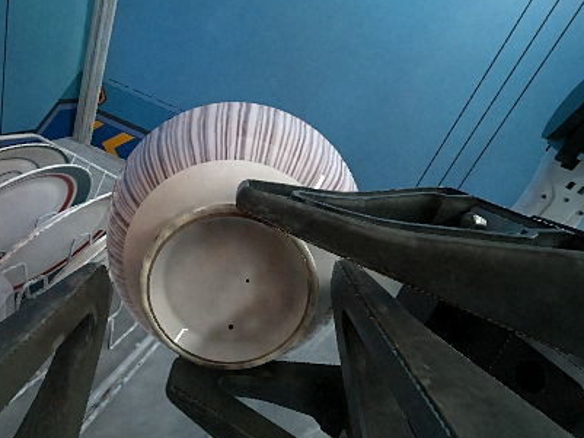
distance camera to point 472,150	73.1 centimeters
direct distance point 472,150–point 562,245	72.6 centimeters
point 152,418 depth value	30.5 centimeters
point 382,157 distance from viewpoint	75.0 centimeters
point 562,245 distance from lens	8.1 centimeters
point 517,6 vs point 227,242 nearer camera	point 227,242
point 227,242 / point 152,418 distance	29.4 centimeters
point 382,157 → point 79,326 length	72.4 centimeters
